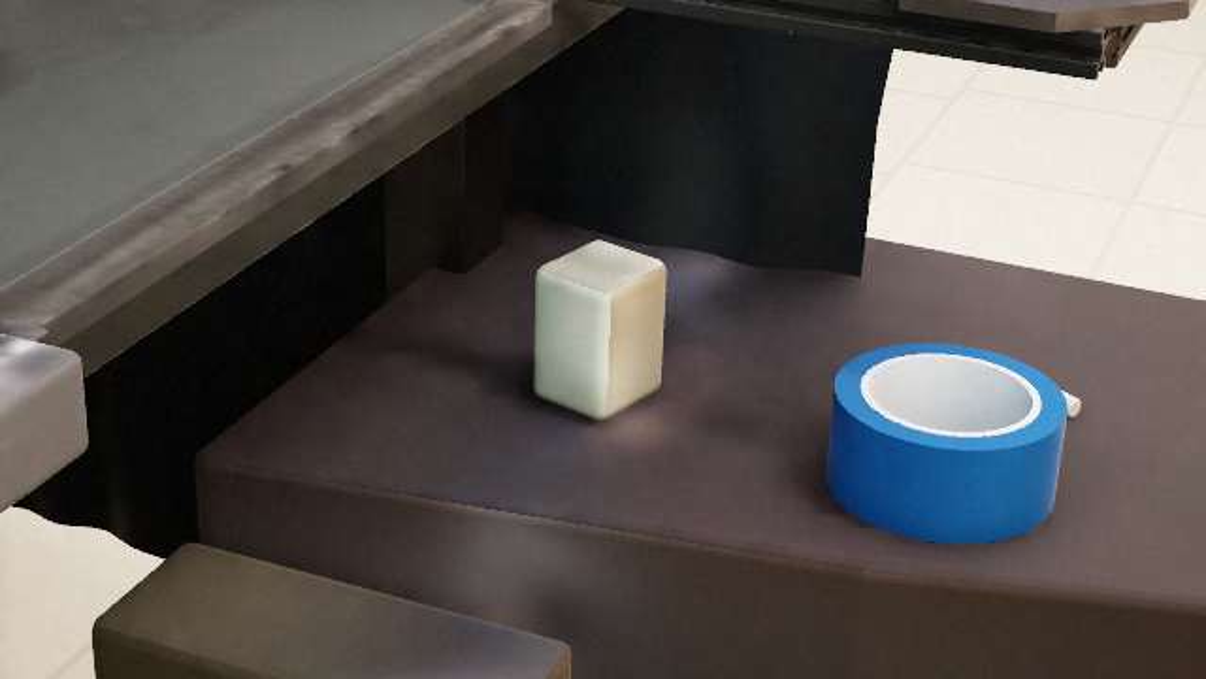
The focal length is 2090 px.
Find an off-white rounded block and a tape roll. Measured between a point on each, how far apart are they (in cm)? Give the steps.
Off-white rounded block: pixel (588, 334), depth ≈ 96.3 cm
Tape roll: pixel (911, 459), depth ≈ 88.3 cm
Gap across the image ≈ 14.7 cm
Depth gap = 96.3 - 88.3 = 8.0 cm
Straight-line distance = √(gap across the image² + depth gap²) = √(14.7² + 8.0²) = 16.7 cm
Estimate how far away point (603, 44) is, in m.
1.134
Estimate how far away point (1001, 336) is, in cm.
108.3
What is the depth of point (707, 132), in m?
1.135
